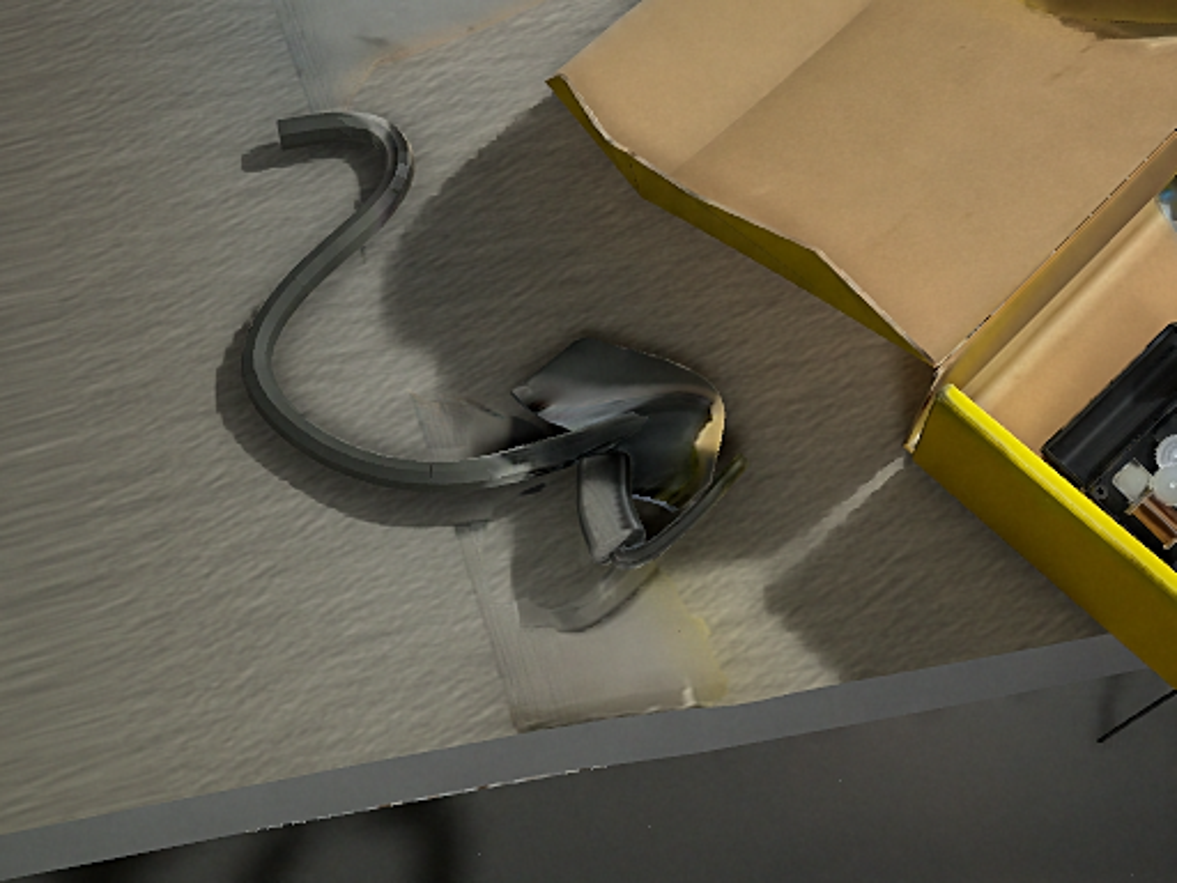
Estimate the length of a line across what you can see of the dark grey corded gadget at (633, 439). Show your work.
Actual span ~ 5.1 cm
Opposite edges: (577, 468), (720, 397)
Span in the image = sqrt((720 - 577)**2 + (468 - 397)**2) = 160 px
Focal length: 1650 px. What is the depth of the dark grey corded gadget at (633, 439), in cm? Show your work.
Depth = focal length * actual span / span in the image = 1650 * 5.1 / 160 = 52.6 cm
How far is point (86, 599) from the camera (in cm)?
50.6
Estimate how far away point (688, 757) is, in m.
1.04
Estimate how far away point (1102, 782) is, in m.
1.03
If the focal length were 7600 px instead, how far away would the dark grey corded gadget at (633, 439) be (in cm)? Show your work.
Depth = focal length * actual span / span in the image = 7600 * 5.1 / 160 = 242.2 cm
